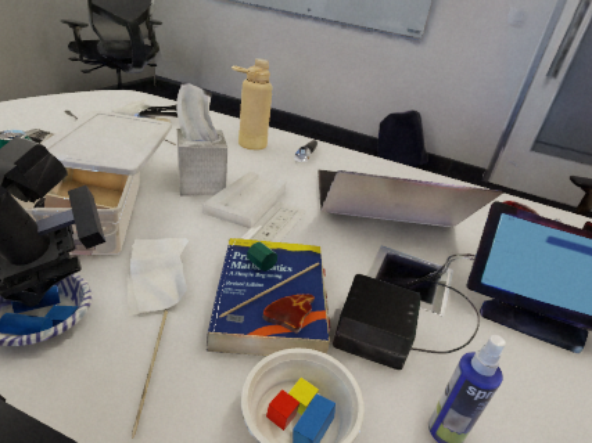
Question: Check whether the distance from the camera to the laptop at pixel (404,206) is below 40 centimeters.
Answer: No.

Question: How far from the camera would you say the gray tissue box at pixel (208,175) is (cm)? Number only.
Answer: 98.5

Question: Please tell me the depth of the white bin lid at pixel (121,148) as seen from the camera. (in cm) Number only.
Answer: 89.9

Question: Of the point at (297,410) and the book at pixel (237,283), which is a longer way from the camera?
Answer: book at pixel (237,283)

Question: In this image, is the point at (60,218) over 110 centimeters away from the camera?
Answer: No.

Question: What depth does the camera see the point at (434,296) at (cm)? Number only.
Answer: 80.1

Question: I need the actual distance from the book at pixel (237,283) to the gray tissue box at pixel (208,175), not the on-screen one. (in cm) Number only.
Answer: 37.3

